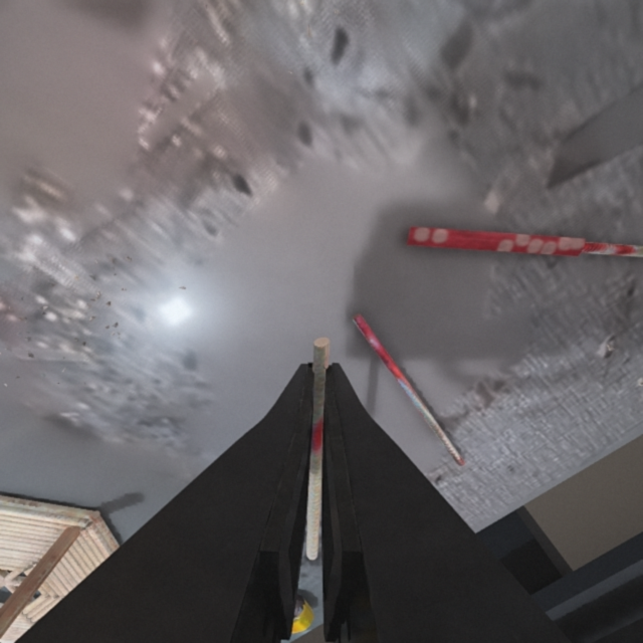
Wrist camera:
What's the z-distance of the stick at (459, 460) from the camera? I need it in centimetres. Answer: 17.3
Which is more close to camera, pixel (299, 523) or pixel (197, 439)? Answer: pixel (299, 523)
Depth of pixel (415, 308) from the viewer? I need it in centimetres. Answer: 14.1
